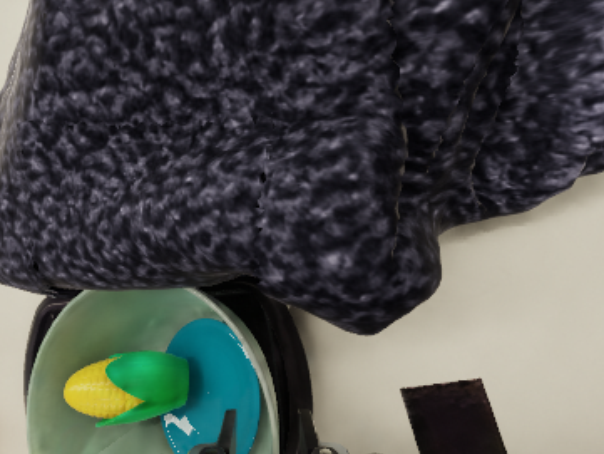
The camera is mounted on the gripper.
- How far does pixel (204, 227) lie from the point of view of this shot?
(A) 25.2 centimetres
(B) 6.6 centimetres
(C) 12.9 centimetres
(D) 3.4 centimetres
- C
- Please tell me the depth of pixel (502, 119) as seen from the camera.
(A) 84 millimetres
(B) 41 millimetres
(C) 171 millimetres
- C
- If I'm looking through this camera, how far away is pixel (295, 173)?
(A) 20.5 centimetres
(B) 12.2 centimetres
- B
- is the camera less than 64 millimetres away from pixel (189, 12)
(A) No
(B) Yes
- A
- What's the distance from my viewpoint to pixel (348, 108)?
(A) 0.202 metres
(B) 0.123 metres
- B
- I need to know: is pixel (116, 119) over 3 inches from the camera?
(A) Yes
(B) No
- A
